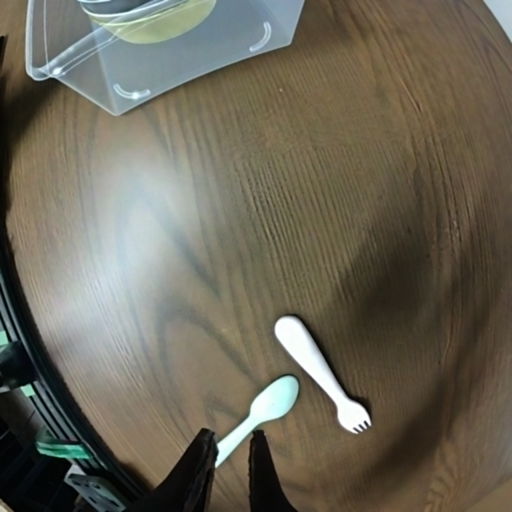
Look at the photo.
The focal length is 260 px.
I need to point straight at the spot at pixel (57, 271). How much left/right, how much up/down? left by 172 millimeters and up by 26 millimeters
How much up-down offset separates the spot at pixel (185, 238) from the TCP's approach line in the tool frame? up by 53 millimeters
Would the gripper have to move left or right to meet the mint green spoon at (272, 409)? right
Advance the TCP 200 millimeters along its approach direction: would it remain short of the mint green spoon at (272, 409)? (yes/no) no
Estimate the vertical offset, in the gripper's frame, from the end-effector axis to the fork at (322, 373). down by 51 millimeters
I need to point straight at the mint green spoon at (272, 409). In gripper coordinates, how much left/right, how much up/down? right by 22 millimeters and down by 83 millimeters
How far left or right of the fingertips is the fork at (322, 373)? right by 62 millimeters
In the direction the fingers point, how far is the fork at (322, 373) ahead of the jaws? 96 millimeters
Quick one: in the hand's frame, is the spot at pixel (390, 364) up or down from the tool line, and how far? down by 60 millimeters
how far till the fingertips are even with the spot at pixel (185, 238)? 122 millimeters
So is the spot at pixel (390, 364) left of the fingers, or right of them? right
